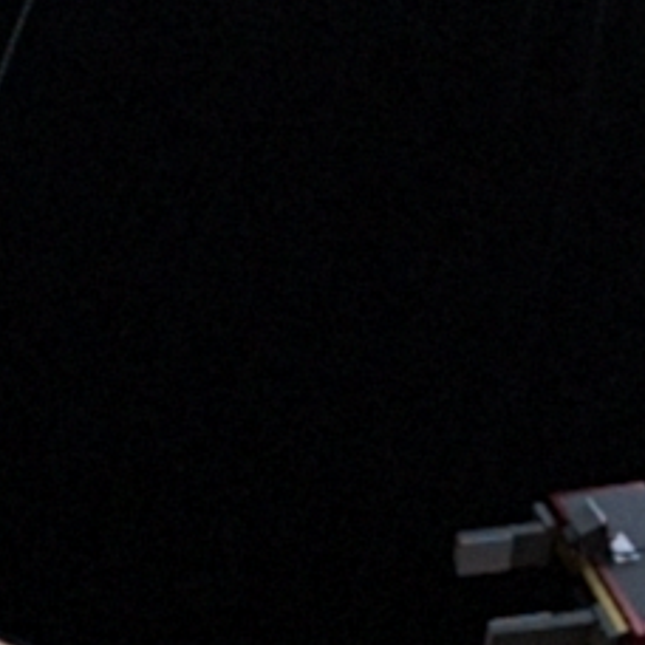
Estimate the distance from the camera to the spot at pixel [46, 306]. Answer in inches. No need to be exact.
That's 39 inches.
What is the distance between the camera and the spot at pixel [482, 157]? Answer in inches. No need to be exact.
Close to 40 inches.
Tell me if the spot at pixel [63, 445] is nearer to the camera than 20 inches.
no
